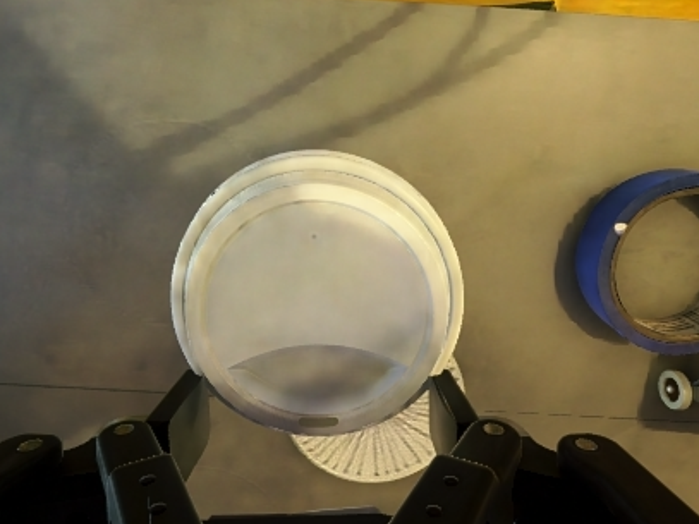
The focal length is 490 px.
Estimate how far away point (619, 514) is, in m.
0.09
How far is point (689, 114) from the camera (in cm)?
25.2
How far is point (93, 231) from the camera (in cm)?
26.4
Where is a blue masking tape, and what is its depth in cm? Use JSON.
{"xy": [596, 275], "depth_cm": 24.3}
